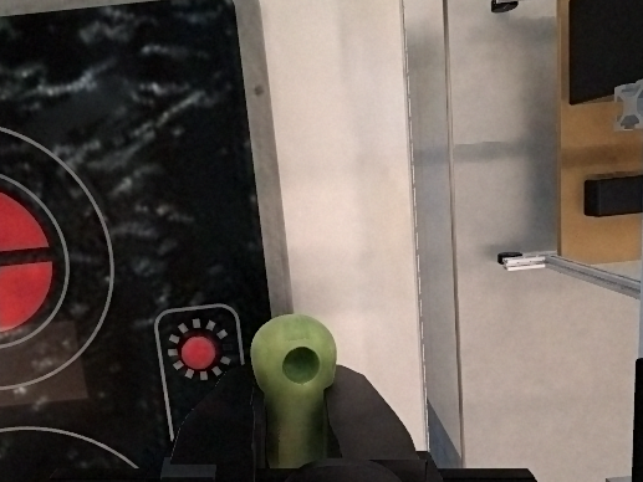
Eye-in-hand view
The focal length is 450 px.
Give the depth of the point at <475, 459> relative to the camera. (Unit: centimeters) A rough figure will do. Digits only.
92
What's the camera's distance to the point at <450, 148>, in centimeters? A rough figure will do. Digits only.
12
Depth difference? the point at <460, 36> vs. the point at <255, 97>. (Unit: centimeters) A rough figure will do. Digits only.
67
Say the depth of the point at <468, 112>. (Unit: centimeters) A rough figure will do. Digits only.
83
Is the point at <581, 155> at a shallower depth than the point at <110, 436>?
No.
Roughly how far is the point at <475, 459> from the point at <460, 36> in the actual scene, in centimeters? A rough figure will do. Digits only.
82
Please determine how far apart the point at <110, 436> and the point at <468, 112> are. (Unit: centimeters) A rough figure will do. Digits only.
81
